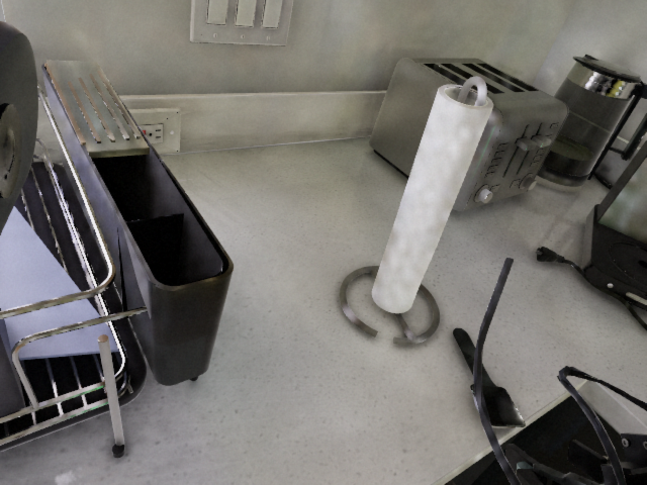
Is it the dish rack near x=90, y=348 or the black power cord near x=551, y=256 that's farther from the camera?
Looks like the black power cord.
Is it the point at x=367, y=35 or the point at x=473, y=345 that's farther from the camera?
Looks like the point at x=367, y=35.
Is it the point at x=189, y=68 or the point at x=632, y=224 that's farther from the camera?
Looks like the point at x=632, y=224.
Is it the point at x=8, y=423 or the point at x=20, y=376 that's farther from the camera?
Looks like the point at x=8, y=423.
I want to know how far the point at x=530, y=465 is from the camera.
Somewhere near 0.391 m.
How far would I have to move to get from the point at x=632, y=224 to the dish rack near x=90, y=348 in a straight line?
It comes to 0.895 m.
